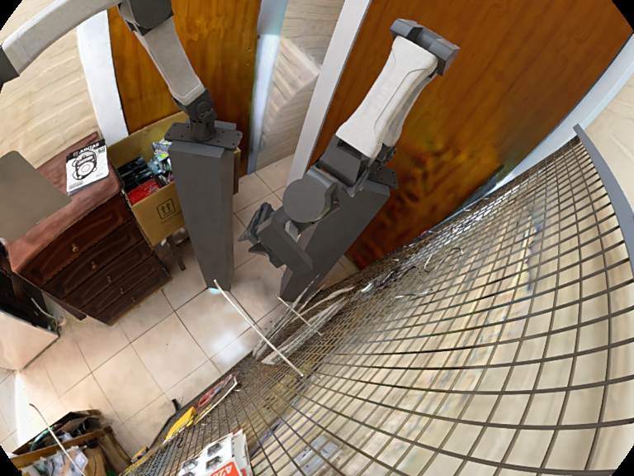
Q1. Give me the range from the camera to the yellow foam filter pack at (x=189, y=416). Report lengths in centimeters. Number only.
A1. 59.1

Q2. Out of the grey wire rack at (x=590, y=149) and the small white gasket card at (x=93, y=169), which one is the farther away?
A2. small white gasket card

Q3. Going by depth from the camera, is the surface at (x=118, y=233) the nearer one relative to the surface at (x=401, y=181)? Reply YES or NO.
A3. YES

